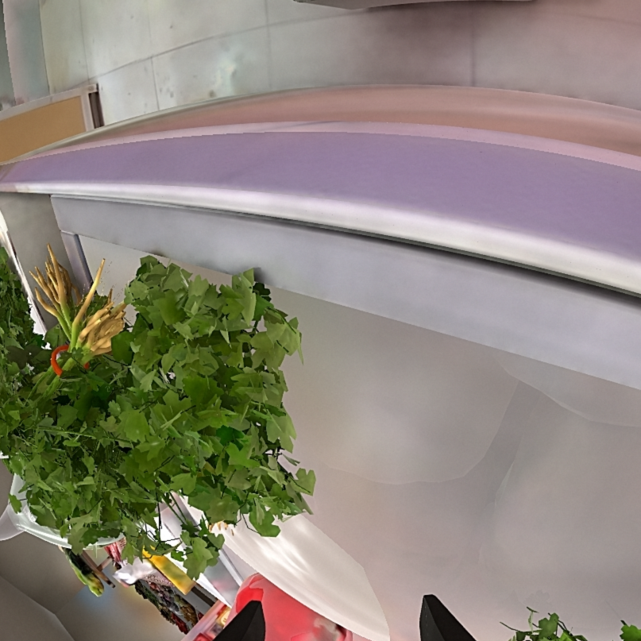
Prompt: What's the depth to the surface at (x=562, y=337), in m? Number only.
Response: 0.108

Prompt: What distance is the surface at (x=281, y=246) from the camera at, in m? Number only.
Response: 0.157

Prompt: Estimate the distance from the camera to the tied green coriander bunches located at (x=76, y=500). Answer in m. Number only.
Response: 0.261

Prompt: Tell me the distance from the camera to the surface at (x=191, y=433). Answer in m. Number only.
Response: 0.214

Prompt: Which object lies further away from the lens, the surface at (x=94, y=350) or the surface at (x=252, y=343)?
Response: surface at (x=94, y=350)

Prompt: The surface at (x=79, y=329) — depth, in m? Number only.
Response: 0.253

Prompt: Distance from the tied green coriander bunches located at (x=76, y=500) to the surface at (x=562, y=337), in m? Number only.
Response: 0.326

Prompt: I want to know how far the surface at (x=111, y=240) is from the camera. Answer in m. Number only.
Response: 0.242

